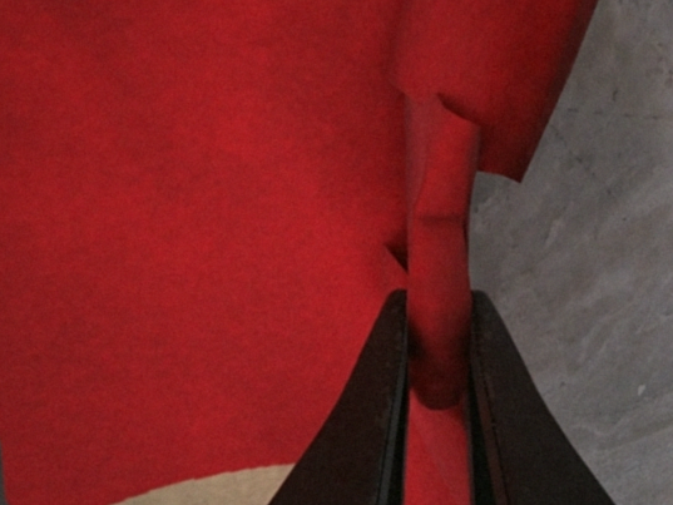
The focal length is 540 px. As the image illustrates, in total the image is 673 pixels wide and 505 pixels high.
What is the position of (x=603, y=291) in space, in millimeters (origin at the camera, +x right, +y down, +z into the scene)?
(137, 20, 259)

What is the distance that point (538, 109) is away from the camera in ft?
0.319

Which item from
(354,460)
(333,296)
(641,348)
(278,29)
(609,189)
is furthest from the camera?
(641,348)

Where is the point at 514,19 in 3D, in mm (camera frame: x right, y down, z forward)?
(37, -49, 104)

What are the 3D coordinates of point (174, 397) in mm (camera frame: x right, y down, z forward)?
(-52, 48, 201)

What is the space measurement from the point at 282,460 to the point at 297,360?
0.164 ft

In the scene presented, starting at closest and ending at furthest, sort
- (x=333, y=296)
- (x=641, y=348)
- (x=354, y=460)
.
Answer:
(x=354, y=460), (x=333, y=296), (x=641, y=348)

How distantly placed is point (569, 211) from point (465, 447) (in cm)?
11.6

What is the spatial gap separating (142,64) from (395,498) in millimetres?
118

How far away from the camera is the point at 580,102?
0.197 metres

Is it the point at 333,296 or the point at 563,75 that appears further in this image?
the point at 333,296

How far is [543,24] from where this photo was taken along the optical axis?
9.6 cm

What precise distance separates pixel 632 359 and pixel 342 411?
27.6 centimetres

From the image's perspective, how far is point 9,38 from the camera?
135 millimetres

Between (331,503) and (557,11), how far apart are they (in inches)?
3.52

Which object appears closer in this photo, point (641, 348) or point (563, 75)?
point (563, 75)

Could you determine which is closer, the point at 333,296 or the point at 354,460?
the point at 354,460

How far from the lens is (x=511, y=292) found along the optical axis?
237mm

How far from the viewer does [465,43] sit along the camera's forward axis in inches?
4.76

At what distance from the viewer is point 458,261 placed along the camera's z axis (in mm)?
101

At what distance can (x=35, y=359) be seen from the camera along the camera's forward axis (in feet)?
0.587

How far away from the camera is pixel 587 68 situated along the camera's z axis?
19.0 cm

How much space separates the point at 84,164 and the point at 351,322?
0.103m
